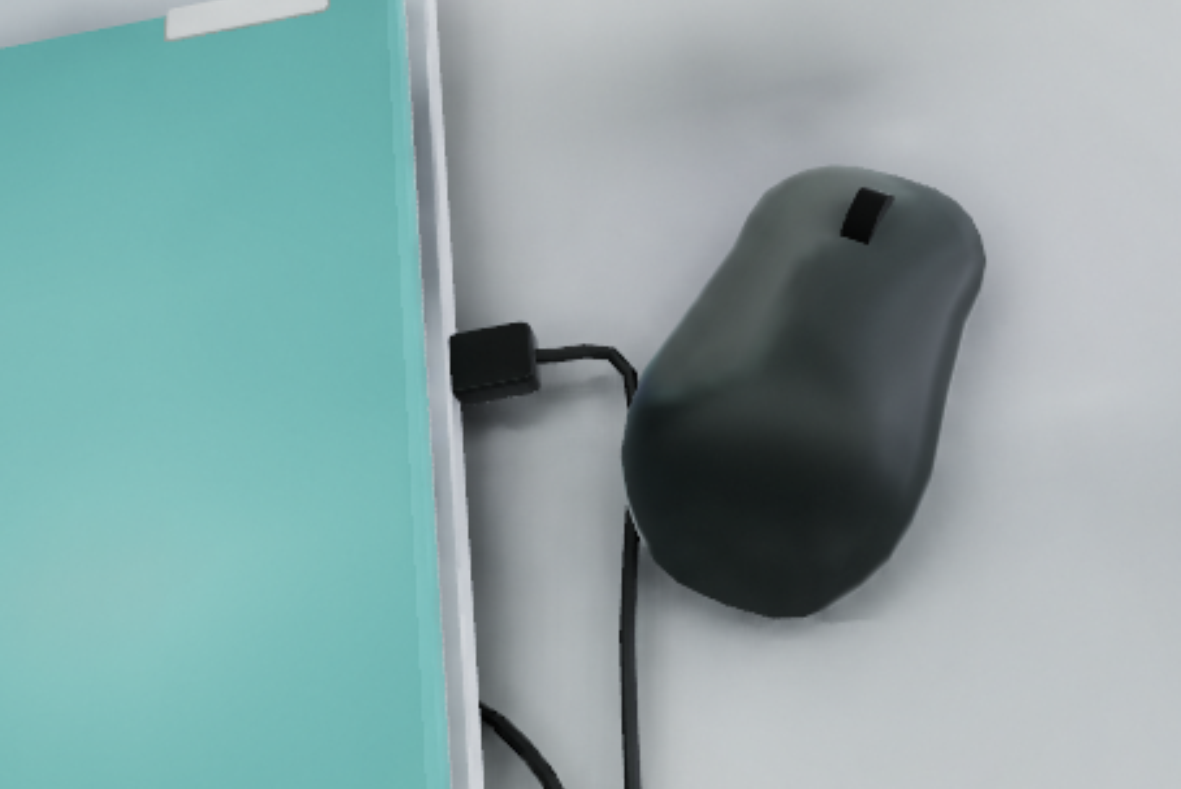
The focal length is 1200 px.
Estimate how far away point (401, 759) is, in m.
0.199
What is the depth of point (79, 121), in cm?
26.2
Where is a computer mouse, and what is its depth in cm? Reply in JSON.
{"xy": [737, 415], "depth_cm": 21.3}
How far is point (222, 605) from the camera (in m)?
0.213
